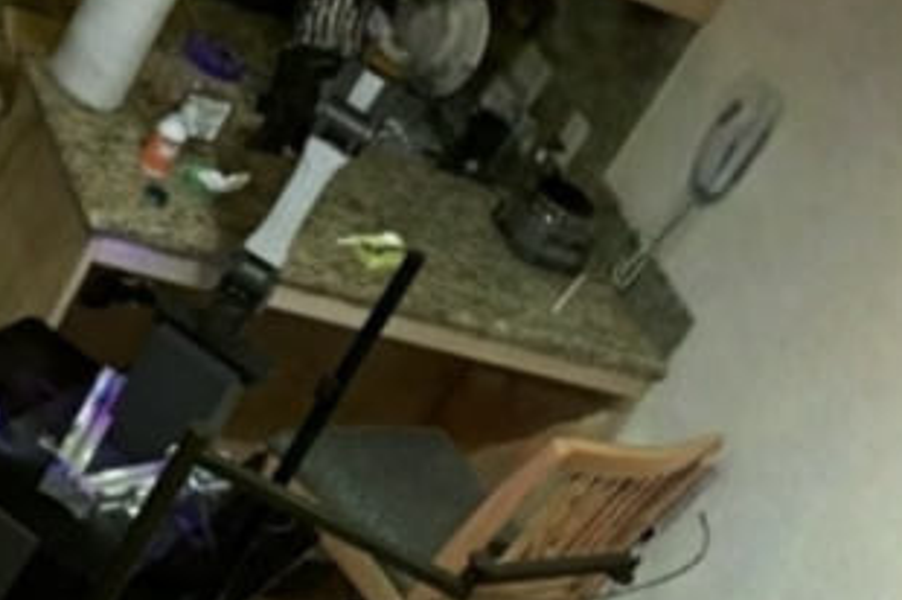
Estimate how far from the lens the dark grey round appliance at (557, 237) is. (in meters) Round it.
In this image, the depth of the dark grey round appliance at (557, 237) is roughly 4.4 m.
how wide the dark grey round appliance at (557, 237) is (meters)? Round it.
The dark grey round appliance at (557, 237) is approximately 0.2 m in width.
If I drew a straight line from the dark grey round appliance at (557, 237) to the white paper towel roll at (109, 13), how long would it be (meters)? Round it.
The 3D distance between the dark grey round appliance at (557, 237) and the white paper towel roll at (109, 13) comes to 1.0 m.
